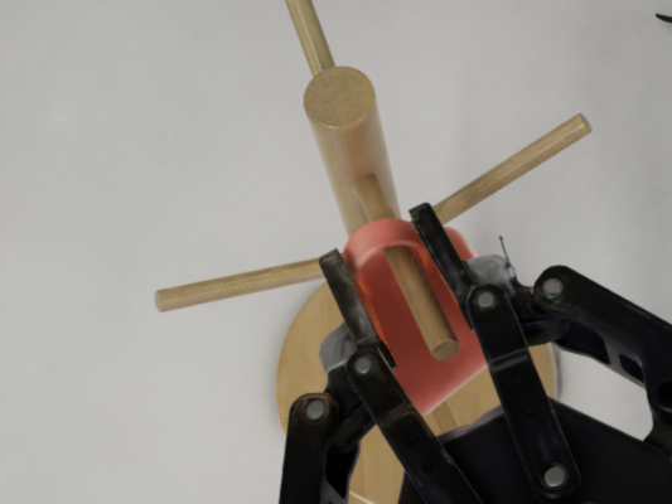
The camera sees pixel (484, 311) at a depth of 32.3 cm.
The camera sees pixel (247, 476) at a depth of 67.0 cm.
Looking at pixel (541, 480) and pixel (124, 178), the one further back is pixel (124, 178).
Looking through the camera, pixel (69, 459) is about 68.9 cm away.
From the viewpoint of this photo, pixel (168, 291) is 43.9 cm away.
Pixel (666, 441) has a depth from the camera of 29.7 cm.
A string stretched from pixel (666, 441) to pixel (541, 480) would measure 3.6 cm.
